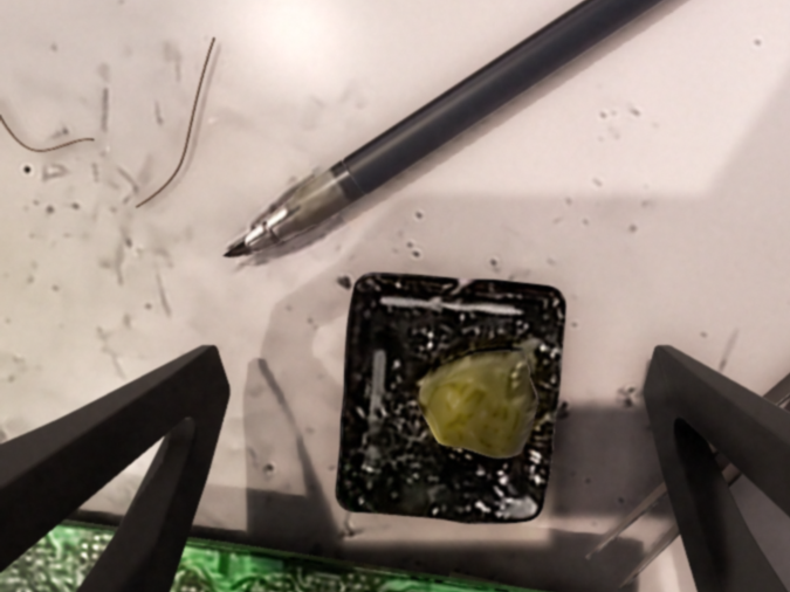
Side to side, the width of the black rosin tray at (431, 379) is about 5 cm.
